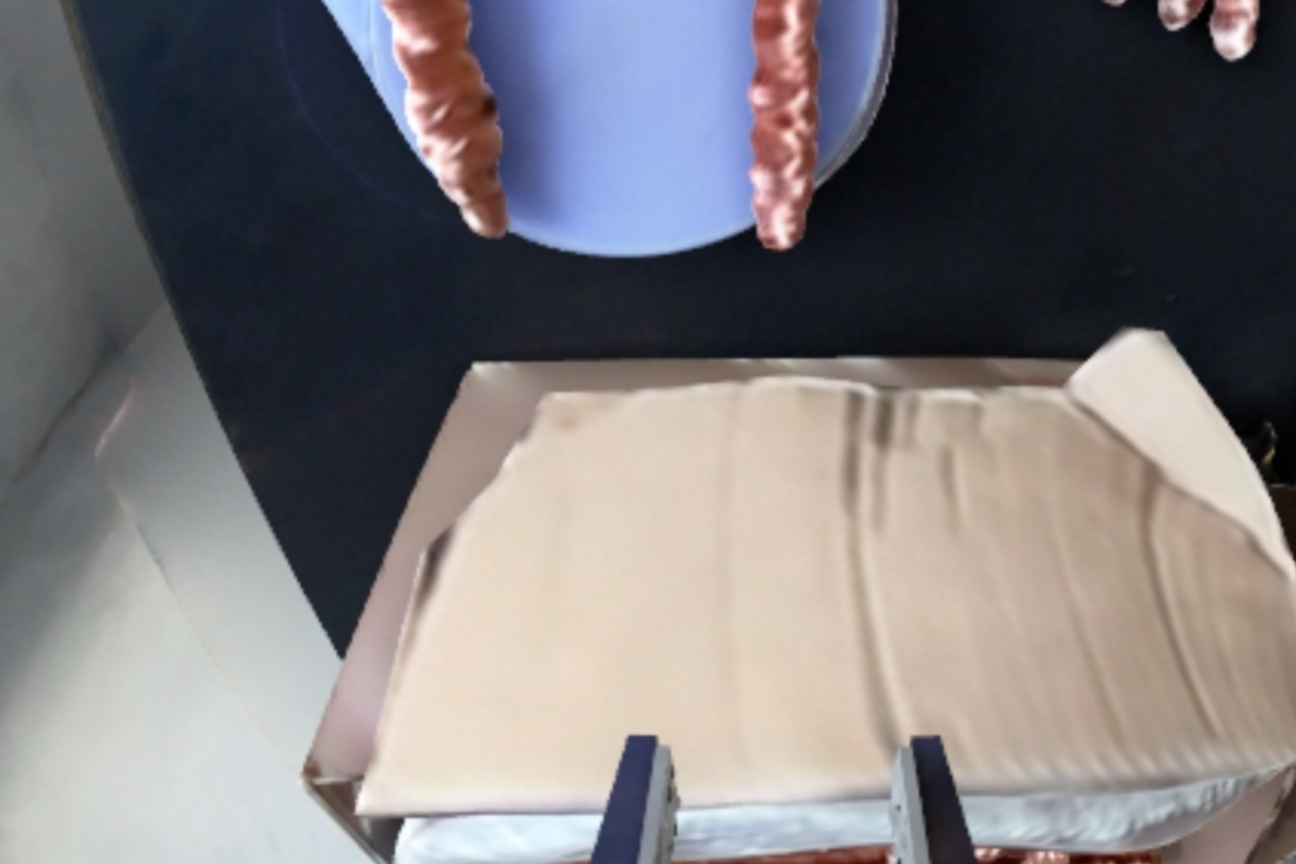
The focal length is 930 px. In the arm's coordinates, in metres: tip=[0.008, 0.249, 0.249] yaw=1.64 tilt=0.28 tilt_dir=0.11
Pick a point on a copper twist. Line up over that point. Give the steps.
Copper twist: pixel (792, 130)
Spot straight below the gripper: (777, 179)
Error right in the image ≈ 0.004 m
Error up in the image ≈ 0.041 m
Image right, in the arm's axes = (cos(yaw), sin(yaw)) = (cos(1.64), sin(1.64)) = (-0.069, 0.998)
Image up, in the arm's axes = (-sin(yaw), cos(yaw)) = (-0.998, -0.069)
Move = error right × image right + error up × image up = 0.004 × (-0.069, 0.998) + 0.041 × (-0.998, -0.069) = (-0.041, 0.001) m
New position = tip + move = (0.008, 0.249) + (-0.041, 0.001) = (-0.033, 0.250) m
Distance to move = √((-0.041)² + 0.001²) = 0.041 m
Lined up already (within 0.02 m)? 0.041 ≥ 0.02, so no
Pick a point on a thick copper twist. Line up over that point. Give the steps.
Thick copper twist: pixel (464, 139)
Spot straight below the gripper: (777, 179)
Error right in the image ≈ -0.078 m
Error up in the image ≈ 0.043 m
Image right, in the arm's axes = (cos(yaw), sin(yaw)) = (cos(1.64), sin(1.64)) = (-0.069, 0.998)
Image up, in the arm's axes = (-sin(yaw), cos(yaw)) = (-0.998, -0.069)
Move = error right × image right + error up × image up = -0.078 × (-0.069, 0.998) + 0.043 × (-0.998, -0.069) = (-0.038, -0.081) m
New position = tip + move = (0.008, 0.249) + (-0.038, -0.081) = (-0.030, 0.168) m
Distance to move = √((-0.038)² + (-0.081)²) = 0.089 m
Lined up already (within 0.02 m)? 0.089 ≥ 0.02, so no
